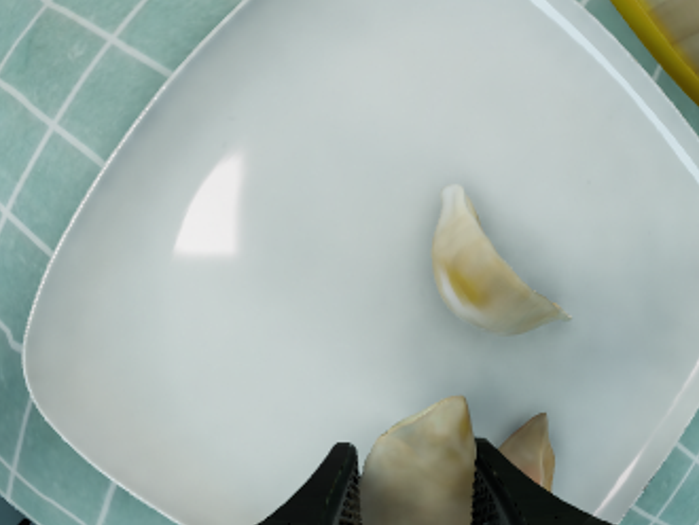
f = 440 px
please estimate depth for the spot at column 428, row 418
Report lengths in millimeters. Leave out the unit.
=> 86
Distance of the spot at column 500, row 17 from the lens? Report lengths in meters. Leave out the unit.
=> 0.138
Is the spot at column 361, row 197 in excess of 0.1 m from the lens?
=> Yes
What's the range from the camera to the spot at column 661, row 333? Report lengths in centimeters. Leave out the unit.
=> 14.9
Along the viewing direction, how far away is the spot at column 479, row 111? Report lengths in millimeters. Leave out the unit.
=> 141
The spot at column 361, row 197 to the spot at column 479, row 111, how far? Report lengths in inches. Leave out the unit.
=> 2.0
